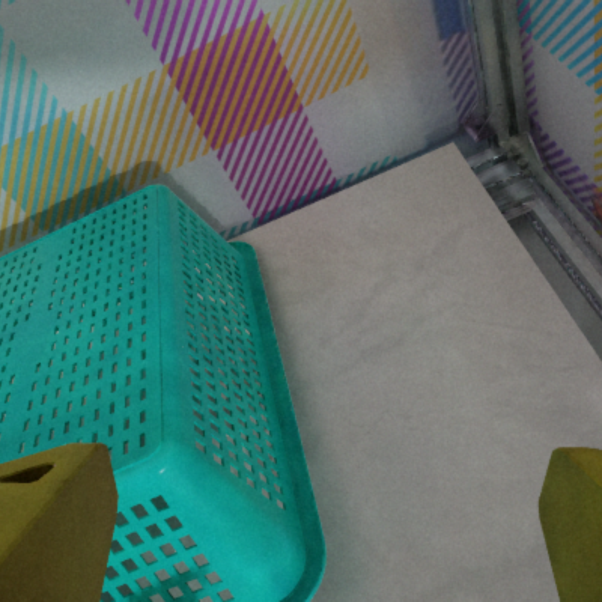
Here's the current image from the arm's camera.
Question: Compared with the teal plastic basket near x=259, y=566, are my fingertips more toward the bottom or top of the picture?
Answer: top

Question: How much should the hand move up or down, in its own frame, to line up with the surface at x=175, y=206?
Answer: down: 4.7in

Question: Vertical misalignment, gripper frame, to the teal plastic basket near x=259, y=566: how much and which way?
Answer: down: 8.2in

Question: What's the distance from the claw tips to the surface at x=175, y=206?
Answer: approx. 16.3in

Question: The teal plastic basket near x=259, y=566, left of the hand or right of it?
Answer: left

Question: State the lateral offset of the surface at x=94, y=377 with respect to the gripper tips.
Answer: left: 4.5in

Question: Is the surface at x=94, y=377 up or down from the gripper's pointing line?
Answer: down

